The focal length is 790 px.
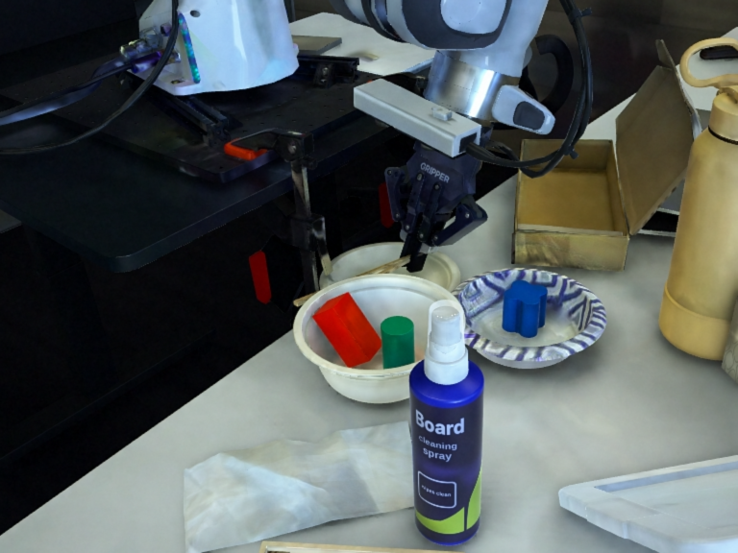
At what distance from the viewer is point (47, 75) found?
1.076 metres

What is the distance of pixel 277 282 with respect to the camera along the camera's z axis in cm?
86.3

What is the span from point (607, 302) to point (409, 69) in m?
0.396

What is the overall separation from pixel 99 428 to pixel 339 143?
1232mm

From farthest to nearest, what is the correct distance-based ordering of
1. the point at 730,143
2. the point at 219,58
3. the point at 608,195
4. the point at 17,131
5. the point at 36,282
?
the point at 36,282, the point at 608,195, the point at 17,131, the point at 219,58, the point at 730,143

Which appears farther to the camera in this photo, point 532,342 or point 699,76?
point 699,76

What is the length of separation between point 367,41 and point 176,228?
527 mm

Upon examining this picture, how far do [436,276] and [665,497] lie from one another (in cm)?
39.2

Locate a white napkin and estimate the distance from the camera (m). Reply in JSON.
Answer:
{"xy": [303, 478], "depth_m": 0.608}

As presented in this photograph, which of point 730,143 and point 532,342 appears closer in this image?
point 730,143

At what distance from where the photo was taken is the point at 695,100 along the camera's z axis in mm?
1282

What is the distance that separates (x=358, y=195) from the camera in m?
2.545

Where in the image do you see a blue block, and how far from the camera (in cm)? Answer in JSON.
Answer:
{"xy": [516, 303], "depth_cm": 75.9}

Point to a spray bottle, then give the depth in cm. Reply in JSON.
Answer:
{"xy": [455, 436], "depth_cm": 51.2}

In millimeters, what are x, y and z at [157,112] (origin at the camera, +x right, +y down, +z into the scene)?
(-247, -191, 924)

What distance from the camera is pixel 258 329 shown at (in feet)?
6.897

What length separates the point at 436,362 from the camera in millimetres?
496

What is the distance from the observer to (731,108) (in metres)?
0.630

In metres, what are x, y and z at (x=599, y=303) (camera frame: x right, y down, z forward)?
(0.217, 0.026, 0.749)

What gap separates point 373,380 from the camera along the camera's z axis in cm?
65.8
